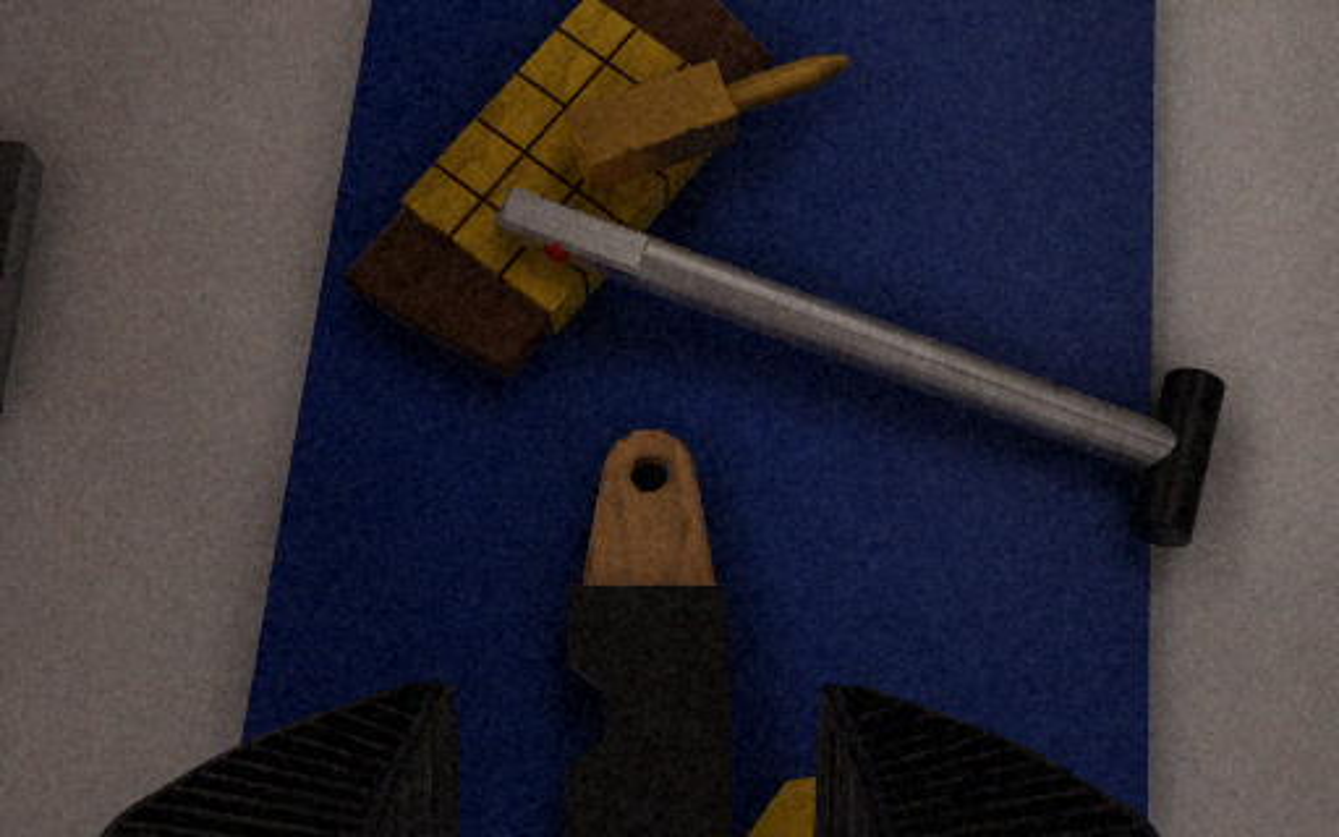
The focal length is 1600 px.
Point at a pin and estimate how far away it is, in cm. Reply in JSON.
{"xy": [699, 105], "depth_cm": 23.7}
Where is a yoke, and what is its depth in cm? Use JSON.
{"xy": [655, 655], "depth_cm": 22.3}
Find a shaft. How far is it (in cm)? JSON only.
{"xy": [1186, 411], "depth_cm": 23.7}
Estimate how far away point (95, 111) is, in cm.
26.3
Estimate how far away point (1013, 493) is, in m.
0.241
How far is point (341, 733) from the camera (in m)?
0.164
